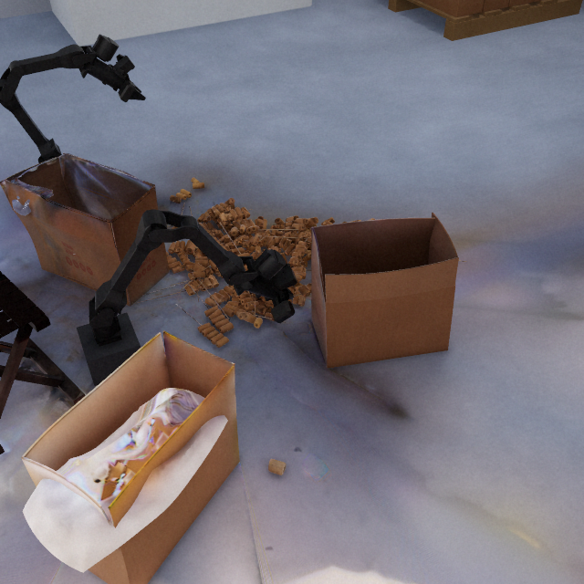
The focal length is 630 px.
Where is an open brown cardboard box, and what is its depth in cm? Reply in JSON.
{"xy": [400, 299], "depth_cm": 161.7}
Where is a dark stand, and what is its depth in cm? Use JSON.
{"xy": [26, 308], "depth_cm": 146.4}
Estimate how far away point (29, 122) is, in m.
2.07
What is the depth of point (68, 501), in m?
1.12
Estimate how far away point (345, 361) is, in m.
1.74
